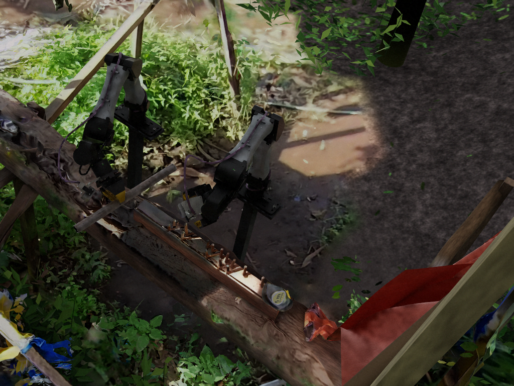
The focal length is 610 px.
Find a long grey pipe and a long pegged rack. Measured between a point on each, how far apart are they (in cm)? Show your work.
Long grey pipe: pixel (92, 219), depth ≈ 186.4 cm
Long pegged rack: pixel (183, 241), depth ≈ 194.7 cm
Offset across the image ≈ 28.2 cm
Depth offset = 194.7 − 186.4 = 8.3 cm
Total distance = √(offset across the image² + depth offset²) = √(28.2² + 8.3²) = 29.4 cm
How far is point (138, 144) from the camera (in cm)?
240.6
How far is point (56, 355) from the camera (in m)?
2.092
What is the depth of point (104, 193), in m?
1.936
